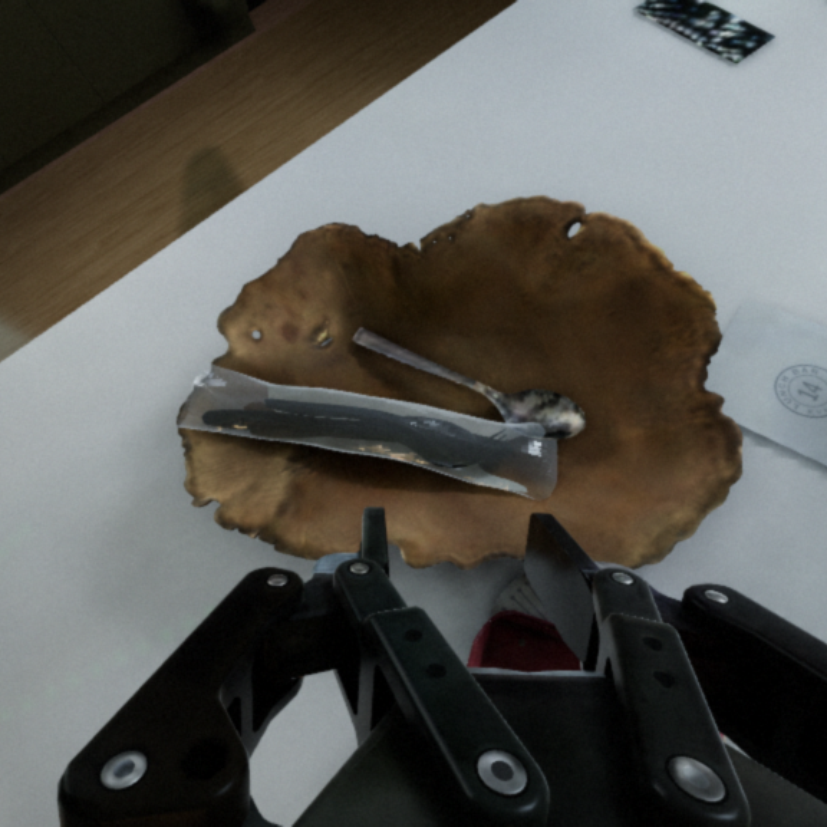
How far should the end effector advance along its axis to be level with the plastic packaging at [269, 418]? 135 mm
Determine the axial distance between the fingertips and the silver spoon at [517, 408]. 152 mm
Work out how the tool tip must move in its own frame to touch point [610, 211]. Right: 150 mm; up: 137 mm; forward: 235 mm
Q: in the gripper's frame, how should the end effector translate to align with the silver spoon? Right: 66 mm; up: 8 mm
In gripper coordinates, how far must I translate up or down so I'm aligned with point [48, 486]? Down: 71 mm
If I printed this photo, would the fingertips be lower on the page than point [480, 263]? Yes
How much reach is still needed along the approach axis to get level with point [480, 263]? 192 mm
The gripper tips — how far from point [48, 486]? 368 mm
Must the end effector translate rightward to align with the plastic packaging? No
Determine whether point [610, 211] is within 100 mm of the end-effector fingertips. No
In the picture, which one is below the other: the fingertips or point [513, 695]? Point [513, 695]
